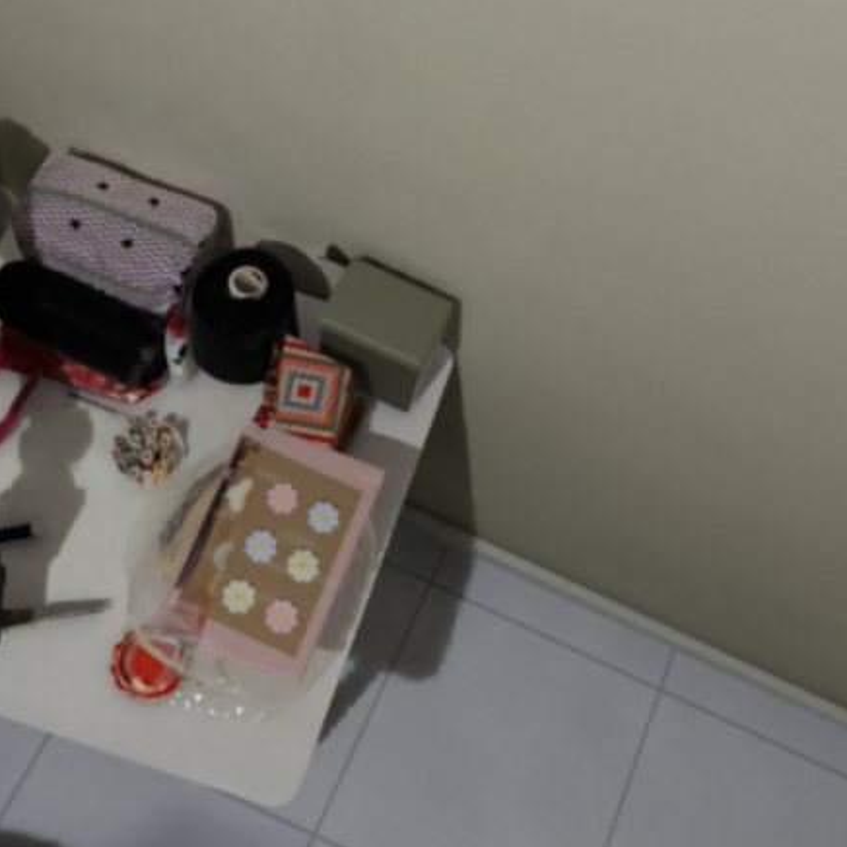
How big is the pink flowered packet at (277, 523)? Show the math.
True size: about 25.5 cm
Opposite edges: (222, 660), (311, 441)
Size in pixels = sqrt((311 - 222)^2 + (660 - 441)^2) = 236 px
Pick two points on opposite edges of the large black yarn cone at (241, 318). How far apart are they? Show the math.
True size: about 17.5 cm
Opposite edges: (234, 248), (248, 384)
Size in pixels = sqrt((248 - 234)^2 + (384 - 248)^2) = 137 px
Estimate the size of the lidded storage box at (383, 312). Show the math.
True size: about 13.6 cm
Opposite edges: (334, 289), (438, 338)
Size in pixels = sqrt((438 - 334)^2 + (338 - 289)^2) = 115 px
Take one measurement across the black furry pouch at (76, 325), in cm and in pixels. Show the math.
True size: about 9.2 cm
Opposite edges: (62, 357), (94, 287)
Size in pixels = sqrt((94 - 62)^2 + (357 - 287)^2) = 77 px
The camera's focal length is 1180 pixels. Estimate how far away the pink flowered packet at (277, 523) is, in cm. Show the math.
Depth = focal length * true size / size in pixels = 1180 * 25.5 / 236 = 127.5 cm
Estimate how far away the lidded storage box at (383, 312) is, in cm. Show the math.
Depth = focal length * true size / size in pixels = 1180 * 13.6 / 115 = 139.5 cm
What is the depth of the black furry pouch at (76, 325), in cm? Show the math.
Depth = focal length * true size / size in pixels = 1180 * 9.2 / 77 = 141.0 cm
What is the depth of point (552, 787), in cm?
205.8
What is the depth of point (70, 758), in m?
1.934
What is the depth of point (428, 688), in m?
2.091
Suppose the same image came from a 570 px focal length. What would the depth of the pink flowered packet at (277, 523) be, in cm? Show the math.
Depth = focal length * true size / size in pixels = 570 * 25.5 / 236 = 61.6 cm
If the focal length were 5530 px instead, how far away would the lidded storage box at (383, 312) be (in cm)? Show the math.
Depth = focal length * true size / size in pixels = 5530 * 13.6 / 115 = 654.0 cm
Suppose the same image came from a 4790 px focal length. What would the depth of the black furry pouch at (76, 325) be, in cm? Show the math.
Depth = focal length * true size / size in pixels = 4790 * 9.2 / 77 = 572.3 cm
